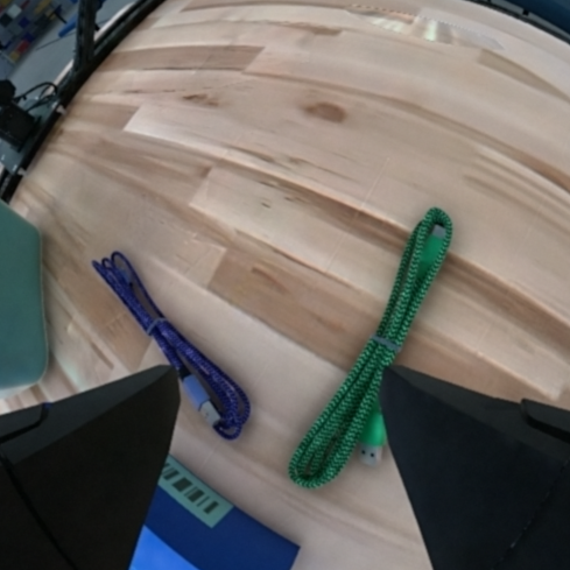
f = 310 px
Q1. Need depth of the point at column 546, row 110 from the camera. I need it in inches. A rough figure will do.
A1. From the viewpoint of this photo, the point at column 546, row 110 is 6in away.

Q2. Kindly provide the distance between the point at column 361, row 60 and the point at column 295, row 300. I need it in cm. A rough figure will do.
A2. The distance of the point at column 361, row 60 from the point at column 295, row 300 is about 21cm.

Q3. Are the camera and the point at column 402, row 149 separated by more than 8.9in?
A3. No

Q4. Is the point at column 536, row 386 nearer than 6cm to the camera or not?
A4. No

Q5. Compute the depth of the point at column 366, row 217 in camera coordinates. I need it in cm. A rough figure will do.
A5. The camera sees the point at column 366, row 217 at a depth of 18cm.

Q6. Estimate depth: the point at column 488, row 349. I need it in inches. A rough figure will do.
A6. The distance from the camera to the point at column 488, row 349 is 6in.

